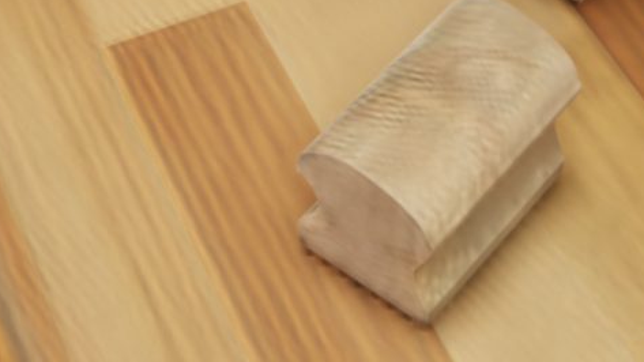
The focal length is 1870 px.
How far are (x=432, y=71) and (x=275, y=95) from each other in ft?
0.164

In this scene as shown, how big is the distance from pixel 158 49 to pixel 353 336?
3.35 inches

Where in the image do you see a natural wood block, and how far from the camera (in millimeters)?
(444, 168), 319 millimeters

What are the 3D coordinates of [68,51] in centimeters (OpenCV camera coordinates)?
(-5.2, -2.7, 38.5)

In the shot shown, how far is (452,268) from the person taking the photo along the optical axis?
0.330 meters

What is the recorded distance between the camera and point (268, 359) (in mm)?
329

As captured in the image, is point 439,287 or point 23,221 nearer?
point 439,287

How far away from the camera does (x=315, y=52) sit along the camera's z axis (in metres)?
0.379

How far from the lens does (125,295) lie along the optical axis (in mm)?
341

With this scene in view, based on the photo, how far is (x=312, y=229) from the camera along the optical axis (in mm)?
338

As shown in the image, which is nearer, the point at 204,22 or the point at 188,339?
the point at 188,339

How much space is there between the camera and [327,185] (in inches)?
12.86

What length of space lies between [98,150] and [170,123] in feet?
0.050

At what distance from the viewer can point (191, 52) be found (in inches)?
15.05

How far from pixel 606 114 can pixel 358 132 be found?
0.205 feet

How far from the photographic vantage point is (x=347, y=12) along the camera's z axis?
38.6cm

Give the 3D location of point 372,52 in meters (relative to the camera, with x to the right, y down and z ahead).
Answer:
(0.010, -0.026, 0.378)

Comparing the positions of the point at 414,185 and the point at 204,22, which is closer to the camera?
the point at 414,185
